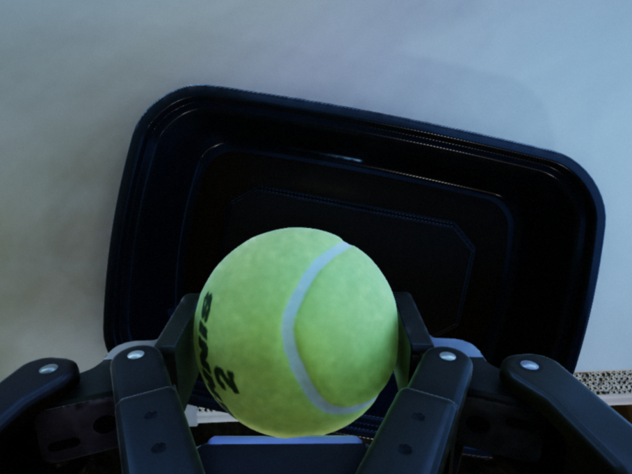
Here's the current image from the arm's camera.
3D distance between the spot at (x=31, y=7) and the spot at (x=99, y=3) = 0.037 m
distance between the spot at (x=341, y=417) and the spot at (x=387, y=340) = 0.025 m
proximity winner the spot at (x=31, y=7) vs the spot at (x=387, y=340) = the spot at (x=387, y=340)
est. distance the spot at (x=564, y=35) to the spot at (x=54, y=231) = 0.298 m
